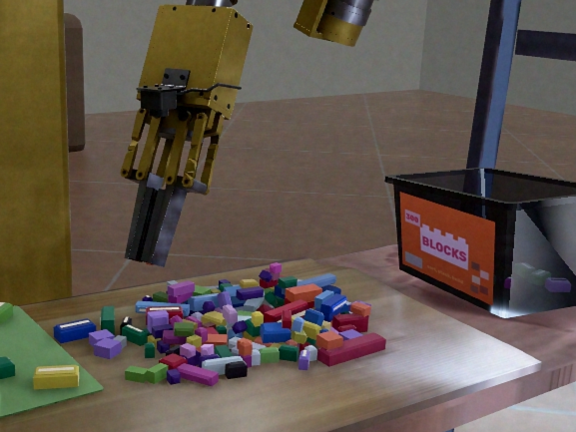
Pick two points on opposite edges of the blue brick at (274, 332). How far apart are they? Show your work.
True span: about 2.7 cm
Endpoints: (259, 332), (291, 332)
Span in the image = 291 - 259 = 32 px
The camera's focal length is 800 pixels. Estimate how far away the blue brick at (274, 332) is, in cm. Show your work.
Distance = focal length * true span / span in the image = 800 * 2.7 / 32 = 67.5 cm
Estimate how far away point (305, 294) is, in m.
0.759
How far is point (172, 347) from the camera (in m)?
0.661
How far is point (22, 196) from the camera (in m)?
1.091
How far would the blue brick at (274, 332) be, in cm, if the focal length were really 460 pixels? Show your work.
Distance = focal length * true span / span in the image = 460 * 2.7 / 32 = 38.8 cm
